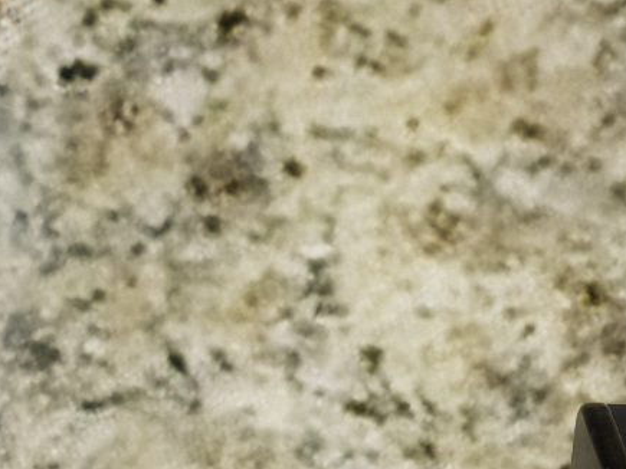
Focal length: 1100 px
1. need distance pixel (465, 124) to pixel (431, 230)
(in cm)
Best guess: 2.7 centimetres.
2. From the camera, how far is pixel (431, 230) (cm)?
About 26.4 centimetres.
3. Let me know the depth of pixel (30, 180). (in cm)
Roughly 26.2 centimetres.
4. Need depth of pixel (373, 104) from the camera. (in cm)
It's 25.9 centimetres away.
